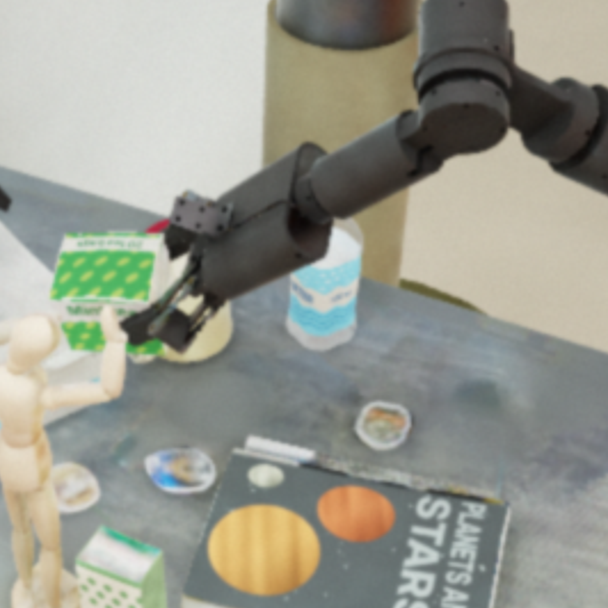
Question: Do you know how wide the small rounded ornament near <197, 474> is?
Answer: 57 millimetres

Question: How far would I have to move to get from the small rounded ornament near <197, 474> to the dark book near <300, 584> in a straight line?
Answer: 182 millimetres

